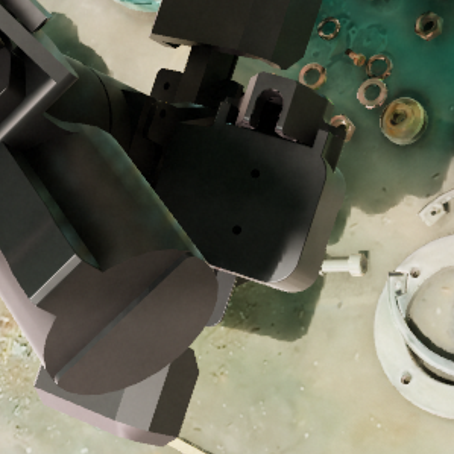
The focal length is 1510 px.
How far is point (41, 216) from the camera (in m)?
0.423
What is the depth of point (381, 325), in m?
0.667
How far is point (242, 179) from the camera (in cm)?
51.0
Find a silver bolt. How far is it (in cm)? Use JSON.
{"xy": [357, 263], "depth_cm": 67.4}
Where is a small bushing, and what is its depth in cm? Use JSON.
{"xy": [415, 111], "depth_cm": 68.0}
